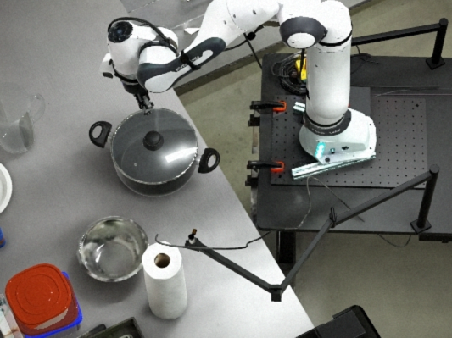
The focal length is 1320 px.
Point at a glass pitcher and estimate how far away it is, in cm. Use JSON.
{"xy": [10, 93], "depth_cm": 375.3}
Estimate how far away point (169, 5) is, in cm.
445.2
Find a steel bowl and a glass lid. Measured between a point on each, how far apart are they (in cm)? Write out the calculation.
Steel bowl: at (100, 246), depth ~ 371.1 cm
Glass lid: at (161, 137), depth ~ 372.7 cm
Difference across the image ~ 35.1 cm
Depth difference = 372.7 - 371.1 = 1.6 cm
Straight-line distance = sqrt(difference across the image**2 + depth difference**2) = sqrt(35.1**2 + 1.6**2) = 35.1 cm
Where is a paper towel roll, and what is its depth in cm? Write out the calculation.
Pixel: (157, 270)
Edges: (145, 283), (184, 278)
Apparent size = sqrt((184 - 145)**2 + (283 - 278)**2) = 39 px
Real size ~ 10.4 cm
Distance = focal length * real size / apparent size = 1320 * 10.4 / 39 = 352.0 cm
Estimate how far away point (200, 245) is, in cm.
334.4
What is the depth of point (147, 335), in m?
3.595
